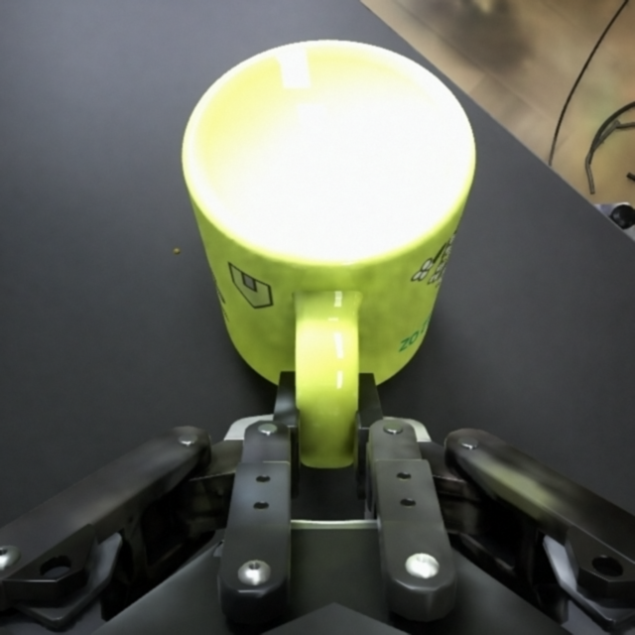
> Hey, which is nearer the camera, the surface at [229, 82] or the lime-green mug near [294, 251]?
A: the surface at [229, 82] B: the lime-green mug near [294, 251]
B: the lime-green mug near [294, 251]
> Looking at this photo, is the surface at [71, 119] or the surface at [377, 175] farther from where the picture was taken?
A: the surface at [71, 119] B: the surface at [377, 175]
A: the surface at [71, 119]
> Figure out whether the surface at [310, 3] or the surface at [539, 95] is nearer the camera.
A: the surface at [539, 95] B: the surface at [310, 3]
B: the surface at [310, 3]
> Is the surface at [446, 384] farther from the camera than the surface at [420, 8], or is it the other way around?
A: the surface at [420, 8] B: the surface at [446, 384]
A: the surface at [420, 8]
